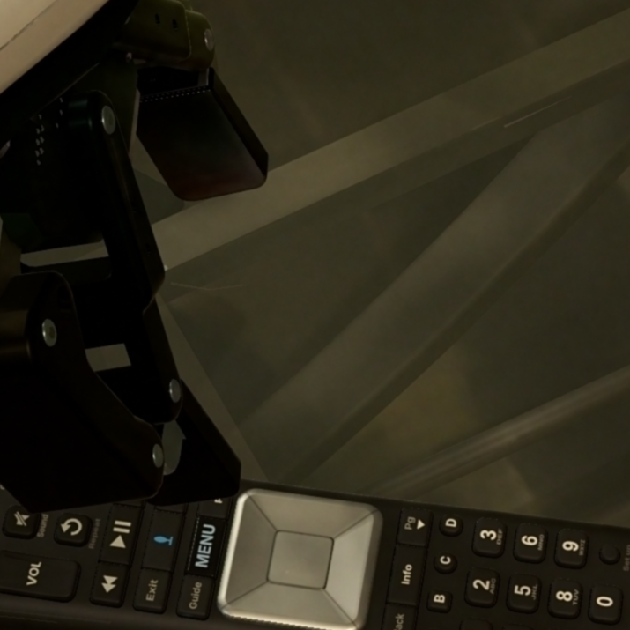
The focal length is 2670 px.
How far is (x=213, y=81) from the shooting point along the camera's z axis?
1.882 feet

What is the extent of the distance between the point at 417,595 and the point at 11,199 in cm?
18.0

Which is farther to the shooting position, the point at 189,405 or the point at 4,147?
the point at 189,405

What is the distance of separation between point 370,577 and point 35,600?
0.078 metres

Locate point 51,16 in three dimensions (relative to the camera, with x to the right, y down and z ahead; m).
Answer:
(-0.038, -0.043, 0.385)

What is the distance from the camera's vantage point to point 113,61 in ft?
1.716

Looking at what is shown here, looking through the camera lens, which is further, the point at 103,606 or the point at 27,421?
the point at 103,606

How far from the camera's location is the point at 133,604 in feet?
2.026

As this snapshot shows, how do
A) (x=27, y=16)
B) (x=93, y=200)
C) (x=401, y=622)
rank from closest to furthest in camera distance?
(x=27, y=16) → (x=93, y=200) → (x=401, y=622)

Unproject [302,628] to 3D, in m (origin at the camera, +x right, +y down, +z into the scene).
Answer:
(-0.003, 0.072, 0.613)

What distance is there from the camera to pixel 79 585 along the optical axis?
62.0 cm

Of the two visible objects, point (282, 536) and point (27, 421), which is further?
point (282, 536)

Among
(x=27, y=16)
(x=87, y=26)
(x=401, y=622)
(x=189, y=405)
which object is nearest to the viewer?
(x=27, y=16)

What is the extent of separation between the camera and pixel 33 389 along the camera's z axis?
1.544 feet

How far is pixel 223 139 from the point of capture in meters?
0.586

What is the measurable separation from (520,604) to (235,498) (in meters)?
0.072

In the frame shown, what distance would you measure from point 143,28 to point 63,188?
45 millimetres

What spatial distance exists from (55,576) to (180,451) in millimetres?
96

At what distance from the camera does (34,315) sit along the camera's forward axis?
18.38 inches

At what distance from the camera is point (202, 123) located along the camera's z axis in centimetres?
58.1

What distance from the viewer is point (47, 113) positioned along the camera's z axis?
0.490m

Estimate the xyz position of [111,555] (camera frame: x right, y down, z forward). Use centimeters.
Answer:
(-4.7, 5.6, 62.3)

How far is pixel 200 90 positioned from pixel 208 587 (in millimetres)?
120
